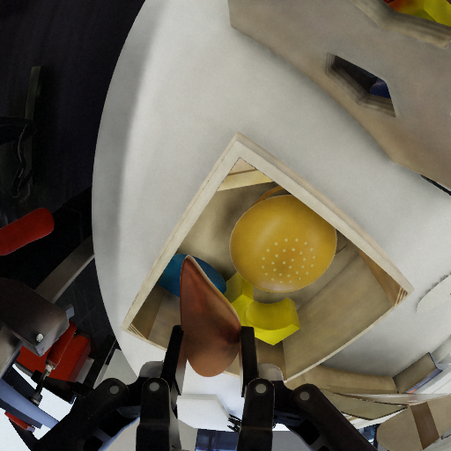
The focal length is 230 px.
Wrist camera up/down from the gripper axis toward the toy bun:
up
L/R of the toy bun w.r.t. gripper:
right
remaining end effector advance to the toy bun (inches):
0.7
